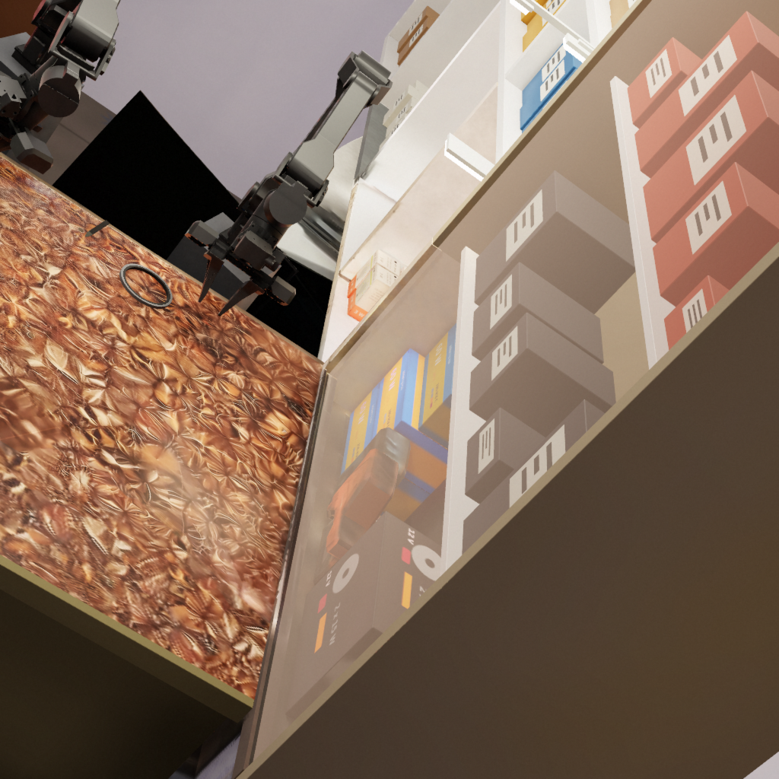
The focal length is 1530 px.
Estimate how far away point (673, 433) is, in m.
1.455
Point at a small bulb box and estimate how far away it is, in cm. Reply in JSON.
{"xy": [369, 265], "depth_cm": 284.8}
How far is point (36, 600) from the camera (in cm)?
179.7
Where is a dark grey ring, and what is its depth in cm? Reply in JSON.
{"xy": [160, 279], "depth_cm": 239.5}
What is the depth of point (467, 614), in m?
1.594
